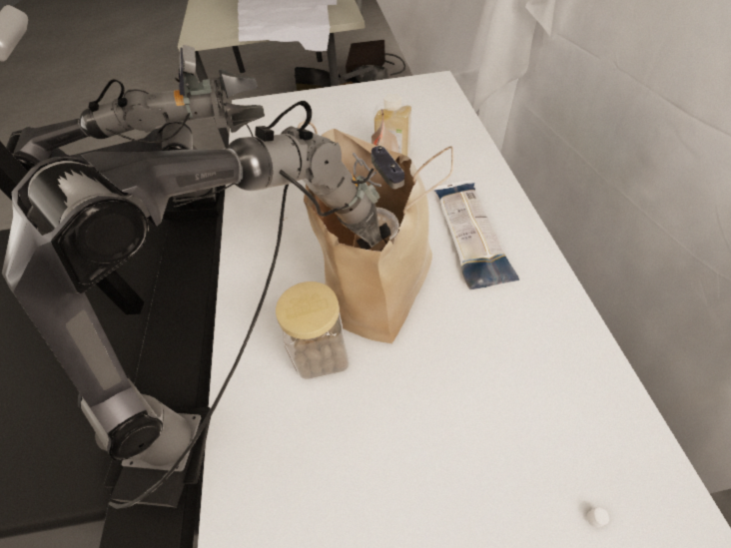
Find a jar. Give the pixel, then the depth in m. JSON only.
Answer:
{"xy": [318, 328], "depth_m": 0.563}

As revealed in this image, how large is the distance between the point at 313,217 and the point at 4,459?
2.240ft

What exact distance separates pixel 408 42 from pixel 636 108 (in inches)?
30.30

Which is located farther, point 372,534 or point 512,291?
point 512,291

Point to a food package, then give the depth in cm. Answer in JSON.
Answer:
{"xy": [466, 222], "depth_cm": 84.9}

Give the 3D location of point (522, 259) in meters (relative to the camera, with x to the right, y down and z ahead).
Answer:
(0.320, -0.030, 0.815)

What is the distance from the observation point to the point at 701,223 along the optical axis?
86.8 centimetres

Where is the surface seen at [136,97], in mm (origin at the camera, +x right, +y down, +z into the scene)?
(-442, -341, 785)

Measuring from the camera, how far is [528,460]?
58.5 cm

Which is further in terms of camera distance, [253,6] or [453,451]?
[253,6]

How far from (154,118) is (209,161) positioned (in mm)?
511

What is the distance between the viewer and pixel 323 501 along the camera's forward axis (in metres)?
0.569

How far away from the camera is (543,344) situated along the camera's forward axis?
69.6 cm

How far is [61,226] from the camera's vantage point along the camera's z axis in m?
0.305

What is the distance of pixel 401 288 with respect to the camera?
631 mm

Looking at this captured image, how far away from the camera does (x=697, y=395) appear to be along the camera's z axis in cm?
83.5

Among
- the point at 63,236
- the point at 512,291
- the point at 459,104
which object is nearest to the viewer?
the point at 63,236

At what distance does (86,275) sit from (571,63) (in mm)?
1365

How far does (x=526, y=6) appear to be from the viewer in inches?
47.64
